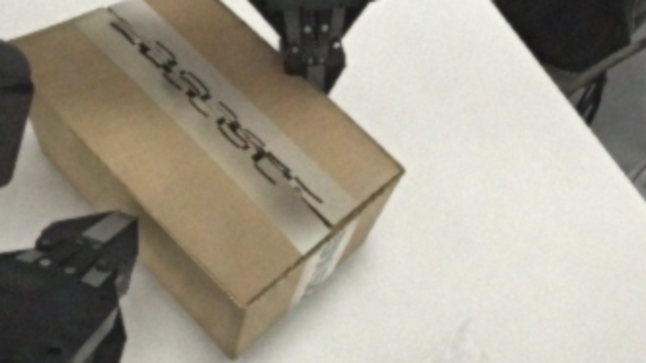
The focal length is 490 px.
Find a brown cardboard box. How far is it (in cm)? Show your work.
Position in the image: (174, 139)
Opposite edges: (88, 11), (327, 275)
Span in the image = √((327 - 88)² + (275 - 11)²) = 356 px
Actual span ≈ 23.2 cm
Distance from the camera = focal length × actual span / span in the image = 490 × 23.2 / 356 = 31.9 cm
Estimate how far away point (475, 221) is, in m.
0.457
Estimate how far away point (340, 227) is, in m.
0.293
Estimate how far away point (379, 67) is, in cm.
53.4
